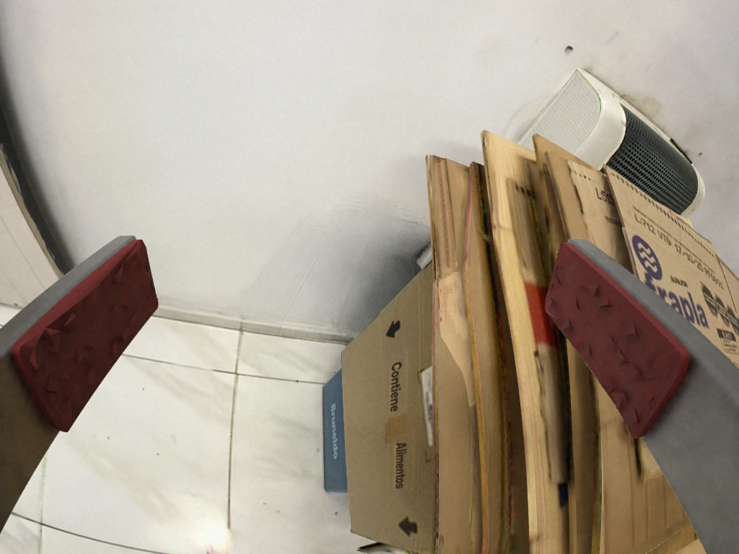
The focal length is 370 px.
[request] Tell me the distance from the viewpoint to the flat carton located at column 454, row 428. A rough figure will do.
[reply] 26 cm
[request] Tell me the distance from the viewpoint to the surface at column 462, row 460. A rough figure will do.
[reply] 25 cm
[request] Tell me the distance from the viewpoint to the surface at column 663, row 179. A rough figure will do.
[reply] 42 cm
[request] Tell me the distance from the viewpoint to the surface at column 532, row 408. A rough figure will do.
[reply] 23 cm
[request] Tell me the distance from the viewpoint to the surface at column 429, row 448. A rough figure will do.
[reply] 41 cm
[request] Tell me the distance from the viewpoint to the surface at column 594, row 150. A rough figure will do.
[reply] 38 cm
